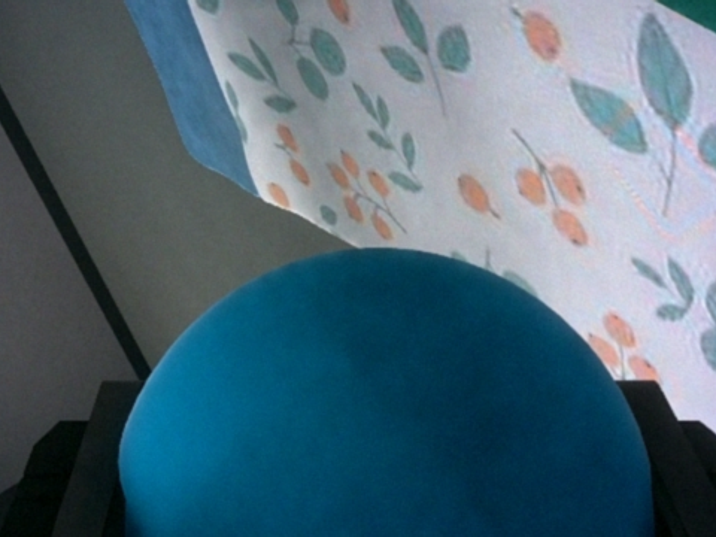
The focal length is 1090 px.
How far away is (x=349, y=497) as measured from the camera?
0.325 feet

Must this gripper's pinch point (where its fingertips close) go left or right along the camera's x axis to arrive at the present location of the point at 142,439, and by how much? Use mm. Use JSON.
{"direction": "left", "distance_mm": 25}

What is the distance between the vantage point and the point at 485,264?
24.01 inches

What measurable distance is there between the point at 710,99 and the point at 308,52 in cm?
30.3

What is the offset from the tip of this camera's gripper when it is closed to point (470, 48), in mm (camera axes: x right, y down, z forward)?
(50, -126, 371)

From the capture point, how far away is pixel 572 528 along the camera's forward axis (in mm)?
103

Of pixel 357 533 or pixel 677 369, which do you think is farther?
pixel 677 369

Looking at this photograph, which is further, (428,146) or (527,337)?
(428,146)

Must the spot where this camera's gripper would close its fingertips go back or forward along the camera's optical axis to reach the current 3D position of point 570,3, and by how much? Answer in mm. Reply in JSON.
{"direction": "forward", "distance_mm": 297}

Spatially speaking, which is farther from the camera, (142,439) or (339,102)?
(339,102)

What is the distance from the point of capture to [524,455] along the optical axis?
0.103 metres

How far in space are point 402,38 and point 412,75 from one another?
0.070 ft

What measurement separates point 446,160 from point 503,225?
0.046 metres

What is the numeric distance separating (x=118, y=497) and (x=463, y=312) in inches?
1.60

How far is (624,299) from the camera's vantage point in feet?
1.709

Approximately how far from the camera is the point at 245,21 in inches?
27.69

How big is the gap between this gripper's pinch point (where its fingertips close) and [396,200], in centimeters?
52.7

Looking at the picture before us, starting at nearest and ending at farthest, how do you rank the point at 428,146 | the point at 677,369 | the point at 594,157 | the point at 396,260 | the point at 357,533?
the point at 357,533 → the point at 396,260 → the point at 594,157 → the point at 677,369 → the point at 428,146

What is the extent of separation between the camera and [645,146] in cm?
44.8

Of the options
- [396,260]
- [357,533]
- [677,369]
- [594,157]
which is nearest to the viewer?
[357,533]

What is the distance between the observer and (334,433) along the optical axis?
10.1 cm

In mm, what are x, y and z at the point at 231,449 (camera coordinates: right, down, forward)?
(-12, 17, 104)

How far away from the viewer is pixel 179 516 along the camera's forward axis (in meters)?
0.105

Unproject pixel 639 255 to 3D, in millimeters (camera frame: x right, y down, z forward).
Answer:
(125, -6, 493)

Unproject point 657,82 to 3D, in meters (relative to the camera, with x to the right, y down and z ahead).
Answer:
(0.114, -0.071, 0.422)

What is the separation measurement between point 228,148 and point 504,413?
0.780 metres
